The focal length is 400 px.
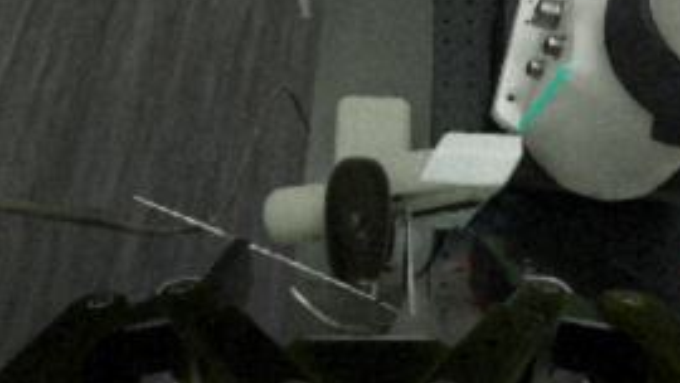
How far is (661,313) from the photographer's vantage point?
91mm

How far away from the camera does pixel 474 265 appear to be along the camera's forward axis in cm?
14.7

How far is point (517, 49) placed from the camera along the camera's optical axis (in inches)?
13.86

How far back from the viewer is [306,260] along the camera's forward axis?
0.373 meters

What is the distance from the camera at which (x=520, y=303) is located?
97 mm

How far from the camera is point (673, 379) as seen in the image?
0.247 ft

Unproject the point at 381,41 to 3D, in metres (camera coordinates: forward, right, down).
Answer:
(0.433, 0.047, -0.163)

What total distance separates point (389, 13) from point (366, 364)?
43.2cm

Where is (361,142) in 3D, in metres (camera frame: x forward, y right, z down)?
(0.357, 0.021, -0.044)

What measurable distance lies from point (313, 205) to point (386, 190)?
0.152 feet

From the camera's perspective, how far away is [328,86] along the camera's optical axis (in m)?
0.420

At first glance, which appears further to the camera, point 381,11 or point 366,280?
point 381,11

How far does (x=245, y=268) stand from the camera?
5.75 inches

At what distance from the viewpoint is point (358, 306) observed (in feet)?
1.181

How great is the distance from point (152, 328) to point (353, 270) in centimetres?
13.8

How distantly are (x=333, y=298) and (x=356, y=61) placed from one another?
0.811ft

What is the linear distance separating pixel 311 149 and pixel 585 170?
243 millimetres

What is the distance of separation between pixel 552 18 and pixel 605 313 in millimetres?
286

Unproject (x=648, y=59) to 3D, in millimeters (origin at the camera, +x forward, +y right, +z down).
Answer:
(211, 169, -72)
